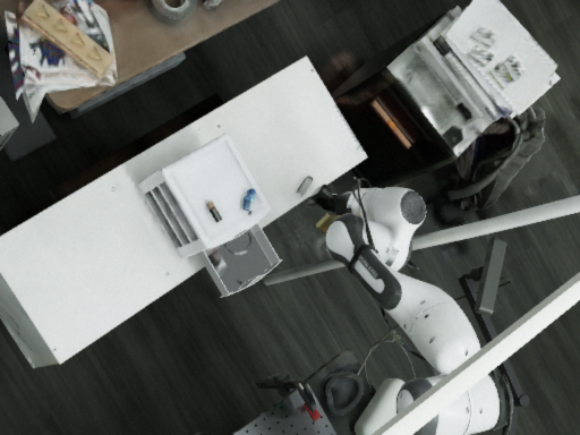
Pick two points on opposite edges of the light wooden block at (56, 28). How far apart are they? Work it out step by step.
True size ≈ 21.9 cm
Edges: (28, 6), (107, 68)
Size in the image = √((107 - 28)² + (68 - 6)²) = 100 px
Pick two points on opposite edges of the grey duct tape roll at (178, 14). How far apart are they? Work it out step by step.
True size ≈ 10.2 cm
Edges: (149, 12), (192, 12)
Size in the image = 192 - 149 = 43 px
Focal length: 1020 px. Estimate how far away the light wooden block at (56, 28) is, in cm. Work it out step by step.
Depth = focal length × true size / size in the image = 1020 × 21.9 / 100 = 223.4 cm
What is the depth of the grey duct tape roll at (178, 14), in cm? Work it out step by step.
Depth = focal length × true size / size in the image = 1020 × 10.2 / 43 = 242.0 cm
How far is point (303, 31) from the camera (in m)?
3.505
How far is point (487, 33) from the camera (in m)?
3.045
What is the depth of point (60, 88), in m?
2.321
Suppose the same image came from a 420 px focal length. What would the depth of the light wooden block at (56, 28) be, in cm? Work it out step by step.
Depth = focal length × true size / size in the image = 420 × 21.9 / 100 = 92.0 cm
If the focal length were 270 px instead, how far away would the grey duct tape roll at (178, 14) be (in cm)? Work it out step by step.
Depth = focal length × true size / size in the image = 270 × 10.2 / 43 = 64.0 cm
